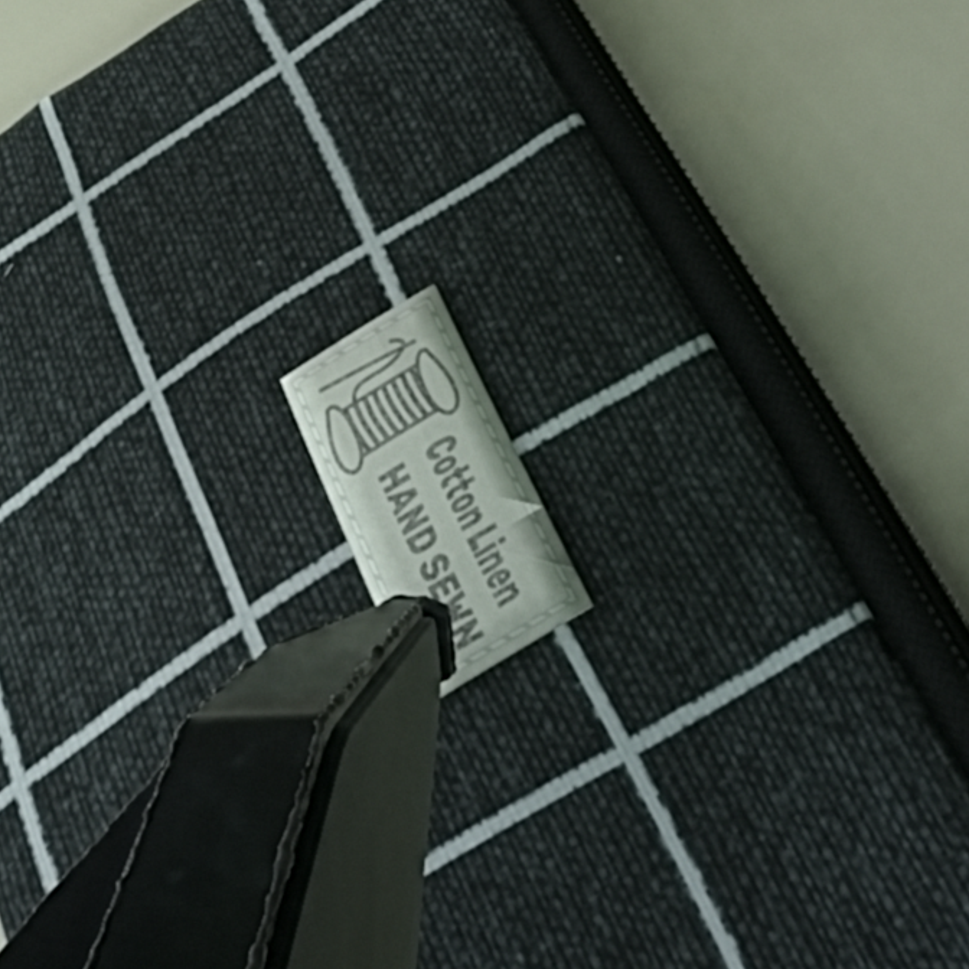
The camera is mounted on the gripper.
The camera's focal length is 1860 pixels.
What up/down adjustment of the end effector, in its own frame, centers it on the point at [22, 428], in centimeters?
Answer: down by 6
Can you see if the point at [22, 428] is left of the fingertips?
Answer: yes
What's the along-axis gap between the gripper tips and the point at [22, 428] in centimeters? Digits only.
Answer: 14
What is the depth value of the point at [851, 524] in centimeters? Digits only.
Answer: 21
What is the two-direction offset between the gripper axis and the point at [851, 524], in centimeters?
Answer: right by 1, then down by 5
